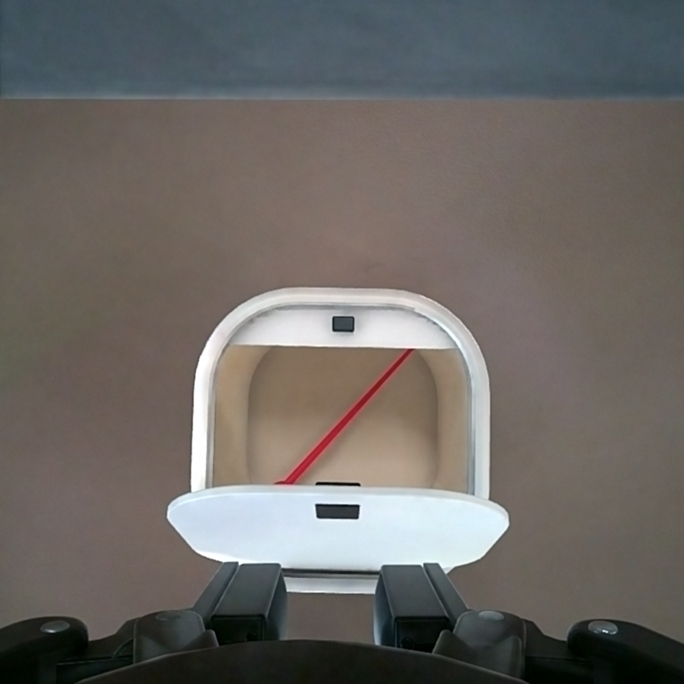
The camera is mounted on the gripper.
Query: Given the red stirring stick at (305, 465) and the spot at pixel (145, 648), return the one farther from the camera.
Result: the red stirring stick at (305, 465)
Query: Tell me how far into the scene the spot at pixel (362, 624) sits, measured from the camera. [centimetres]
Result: 42.5 cm
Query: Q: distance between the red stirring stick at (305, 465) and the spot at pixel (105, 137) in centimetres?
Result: 24.3 cm
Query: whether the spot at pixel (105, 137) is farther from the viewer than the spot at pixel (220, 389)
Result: yes
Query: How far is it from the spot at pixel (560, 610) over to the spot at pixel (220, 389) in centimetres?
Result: 24.8 cm
